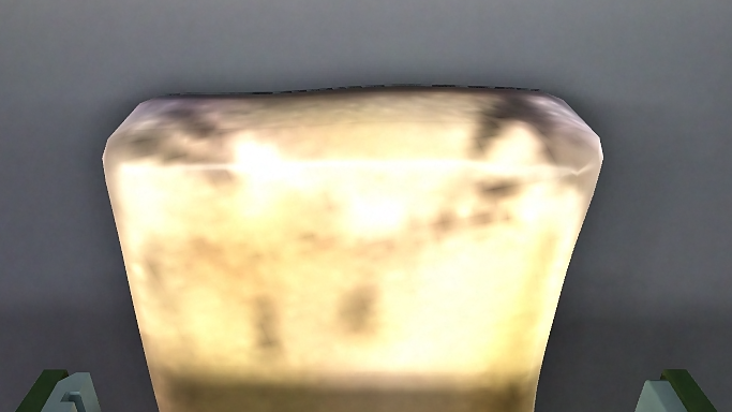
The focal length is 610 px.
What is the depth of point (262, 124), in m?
0.092
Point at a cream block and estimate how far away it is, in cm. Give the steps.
Position in the image: (347, 363)
Endpoints: (131, 296), (559, 296)
Apparent size = 559 - 131 = 428 px
Actual size ≈ 7.0 cm
Depth = focal length × actual size / apparent size = 610 × 7.0 / 428 = 10.0 cm
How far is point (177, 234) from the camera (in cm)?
9.4
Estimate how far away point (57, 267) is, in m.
0.125
